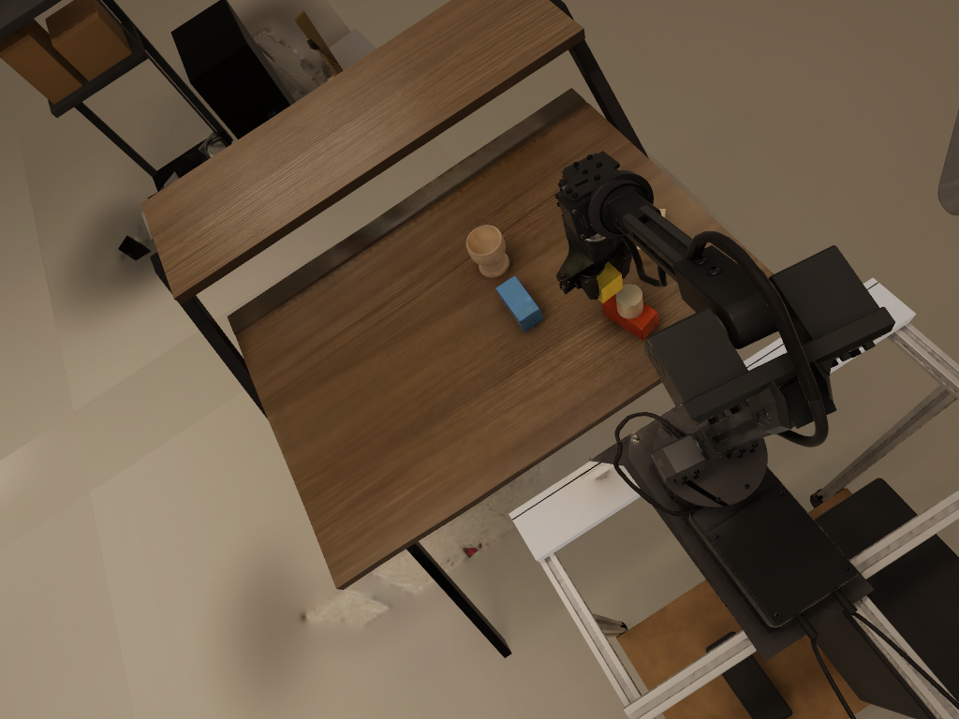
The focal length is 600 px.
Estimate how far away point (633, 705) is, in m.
0.581
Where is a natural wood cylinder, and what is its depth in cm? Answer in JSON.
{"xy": [625, 306], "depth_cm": 67.7}
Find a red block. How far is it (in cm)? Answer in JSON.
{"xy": [639, 324], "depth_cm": 69.5}
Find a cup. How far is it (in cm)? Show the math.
Position in the image: (494, 262)
Opposite edges: (479, 226), (496, 276)
Size in the image = sqrt((496 - 479)^2 + (276 - 226)^2) = 53 px
Physical size ≈ 7.1 cm
Depth = focal length * physical size / size in the image = 600 * 7.1 / 53 = 80.4 cm
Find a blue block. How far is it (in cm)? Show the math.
Position in the image: (525, 306)
Opposite edges: (504, 282), (535, 324)
Size in the image = sqrt((535 - 504)^2 + (324 - 282)^2) = 52 px
Physical size ≈ 6.7 cm
Depth = focal length * physical size / size in the image = 600 * 6.7 / 52 = 77.3 cm
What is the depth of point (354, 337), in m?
0.831
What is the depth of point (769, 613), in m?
0.529
